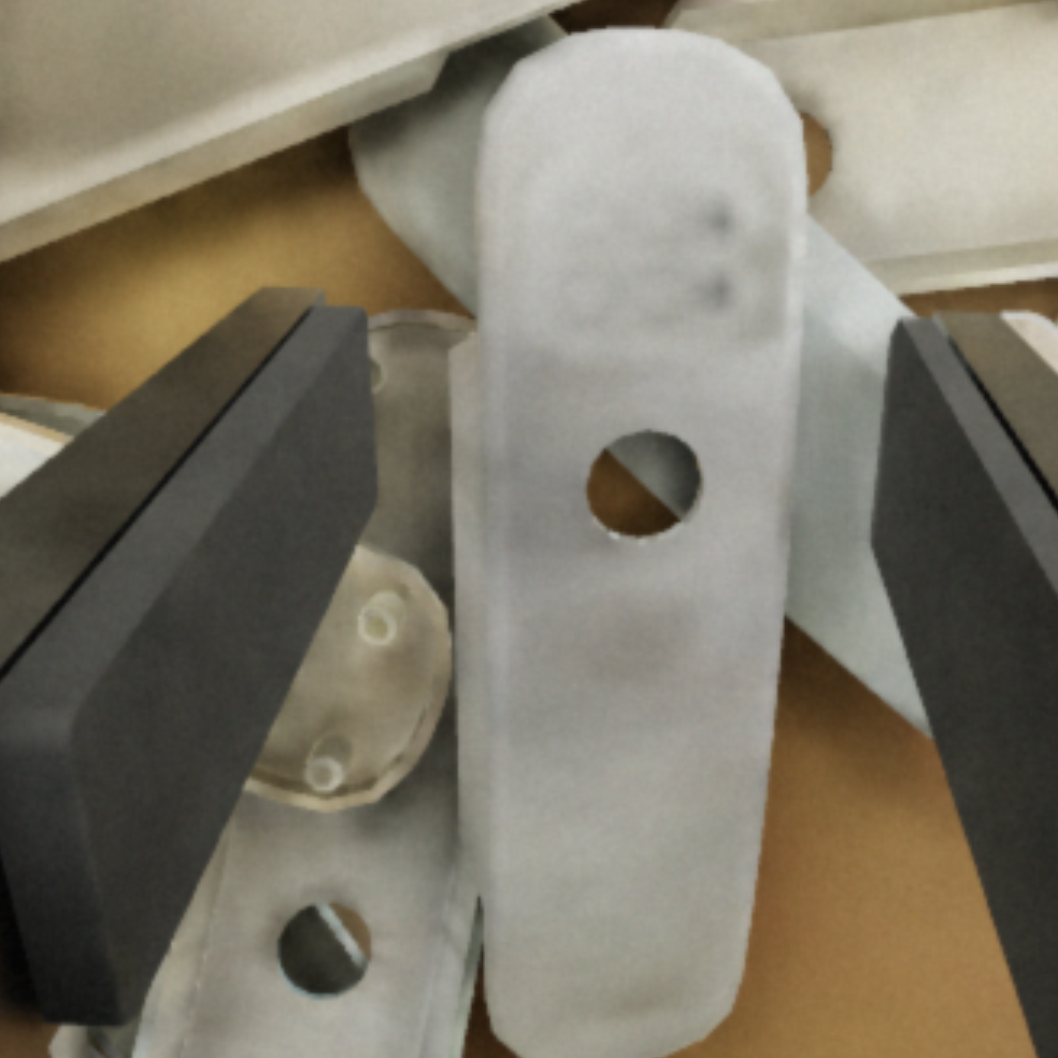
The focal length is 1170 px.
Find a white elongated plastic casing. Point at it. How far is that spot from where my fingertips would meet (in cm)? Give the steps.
Where the fingertips would meet: at (624, 413), depth ≈ 7.8 cm
White elongated plastic casing: at (633, 853), depth ≈ 9.9 cm
Forward = object depth − fingertip depth = 9.9 − 7.8 = 2.1 cm
Right of the fingertips ≈ 0.1 cm
Down from the fingertips ≈ 3.7 cm
Straight-line distance = √(forward² + right² + down²) = √(2.1² + 0.1² + 3.7²) = 4.3 cm
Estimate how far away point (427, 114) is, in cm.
10.2
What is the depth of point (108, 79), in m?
0.083
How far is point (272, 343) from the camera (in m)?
0.067
